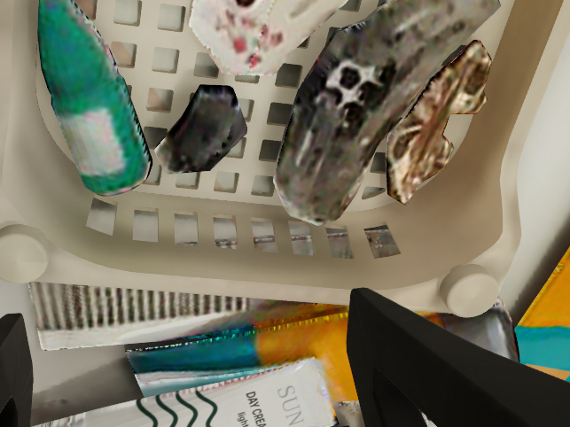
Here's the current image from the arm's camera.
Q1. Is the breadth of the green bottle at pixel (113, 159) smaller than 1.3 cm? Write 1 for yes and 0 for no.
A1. 0

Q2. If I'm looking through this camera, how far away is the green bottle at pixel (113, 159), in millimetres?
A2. 216

